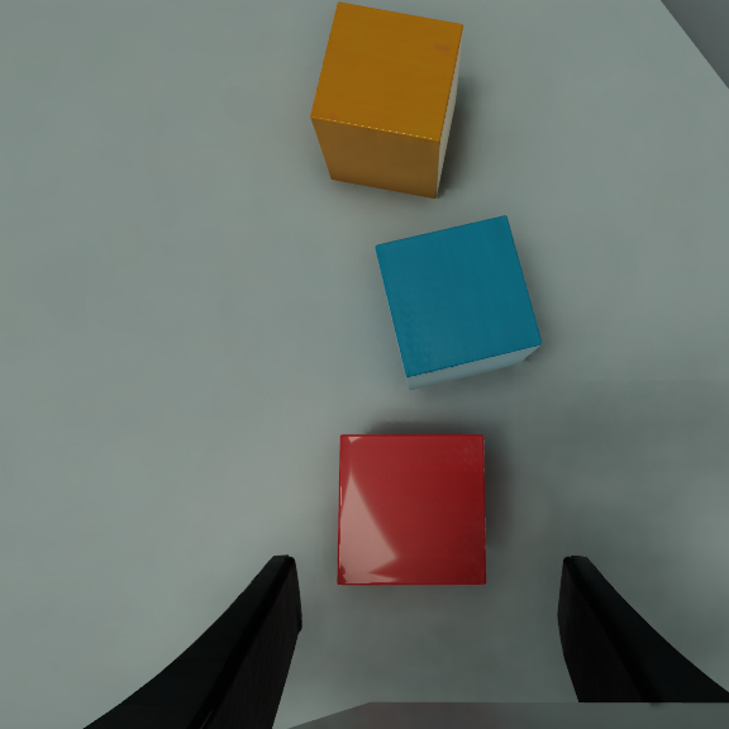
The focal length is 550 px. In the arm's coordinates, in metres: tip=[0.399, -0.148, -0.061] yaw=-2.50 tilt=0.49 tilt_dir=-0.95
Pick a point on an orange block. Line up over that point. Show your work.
Orange block: at (389, 84)
Spot straight below the gripper: (430, 579)
Gap right in the picture ~ -0.013 m
Gap up in the picture ~ 0.142 m
Picture right, in the arm's axes = (cos(yaw), sin(yaw)) = (cos(-2.50), sin(-2.50)) = (-0.801, -0.598)
Picture up, in the arm's axes = (-sin(yaw), cos(yaw)) = (0.598, -0.801)
Move = gap right * picture right + gap up * picture up = -0.013 * (-0.801, -0.598) + 0.142 * (0.598, -0.801) = (0.095, -0.106) m
Goal = tip + move = (0.399, -0.148) + (0.095, -0.106) = (0.494, -0.254) m
Distance to move = sqrt(0.095**2 + (-0.106)**2) = 0.142 m
Lined up before the move (within 0.02 m)? 0.142 >= 0.02, so no
